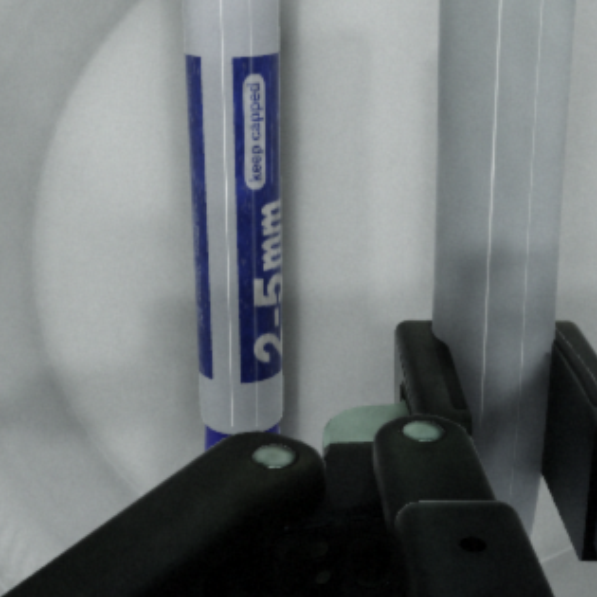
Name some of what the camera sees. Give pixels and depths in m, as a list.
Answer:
- large white marker (501, 0): 0.136 m

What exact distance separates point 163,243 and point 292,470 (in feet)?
0.35

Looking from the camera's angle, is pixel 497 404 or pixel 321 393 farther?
pixel 321 393

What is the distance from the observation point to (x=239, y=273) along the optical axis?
0.20 m

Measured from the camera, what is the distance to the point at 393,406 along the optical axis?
0.476ft

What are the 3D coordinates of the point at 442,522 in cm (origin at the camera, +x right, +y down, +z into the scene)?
(1.4, 2.1, 10.1)

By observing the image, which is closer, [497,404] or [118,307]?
[497,404]

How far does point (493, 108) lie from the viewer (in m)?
0.14

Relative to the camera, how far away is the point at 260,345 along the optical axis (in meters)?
0.21

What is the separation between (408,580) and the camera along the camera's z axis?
0.10 m

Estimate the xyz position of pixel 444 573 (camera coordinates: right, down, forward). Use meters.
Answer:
(0.013, 0.024, 0.093)

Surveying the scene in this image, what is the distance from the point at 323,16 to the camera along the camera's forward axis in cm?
20.0

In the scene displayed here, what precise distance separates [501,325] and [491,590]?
0.07m

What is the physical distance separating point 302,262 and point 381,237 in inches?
0.68

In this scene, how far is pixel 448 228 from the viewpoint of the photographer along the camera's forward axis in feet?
0.50

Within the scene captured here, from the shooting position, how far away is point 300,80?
0.670 feet

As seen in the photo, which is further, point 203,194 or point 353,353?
point 353,353

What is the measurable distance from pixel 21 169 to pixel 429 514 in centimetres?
13.4
